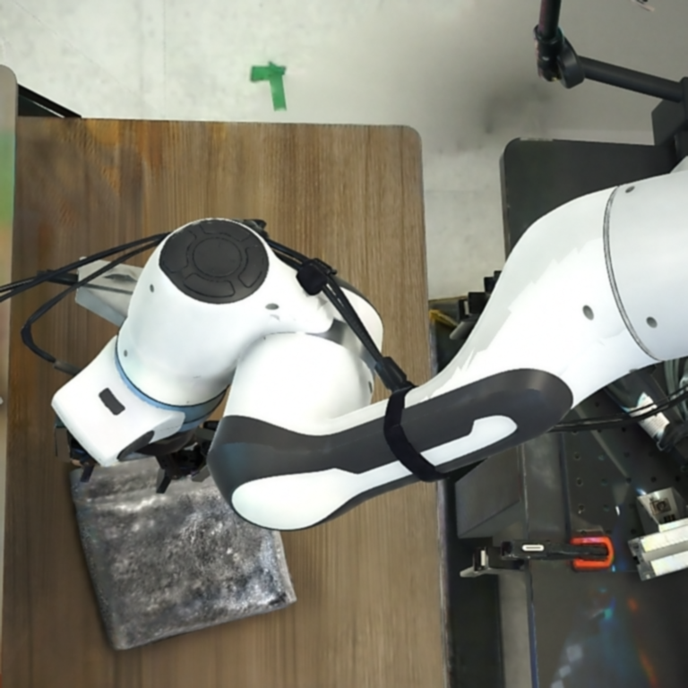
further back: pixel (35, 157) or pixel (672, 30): pixel (672, 30)
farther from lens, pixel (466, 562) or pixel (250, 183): pixel (466, 562)
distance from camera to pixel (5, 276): 132 centimeters
